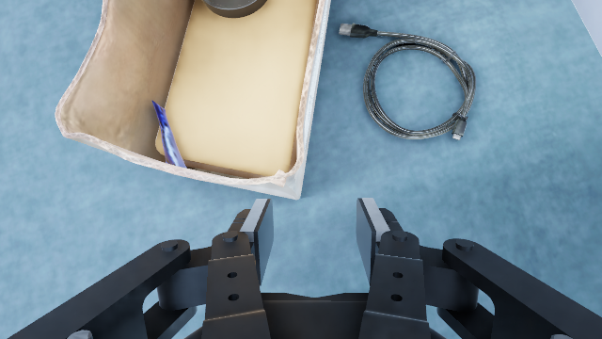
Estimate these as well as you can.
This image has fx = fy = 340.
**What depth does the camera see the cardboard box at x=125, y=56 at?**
24.4 centimetres.

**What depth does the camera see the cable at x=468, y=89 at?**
34.4 centimetres.

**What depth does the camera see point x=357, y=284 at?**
33.2 centimetres.

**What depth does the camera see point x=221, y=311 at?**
7.1 centimetres.

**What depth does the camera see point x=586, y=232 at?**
32.8 centimetres.

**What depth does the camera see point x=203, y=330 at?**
6.2 centimetres.

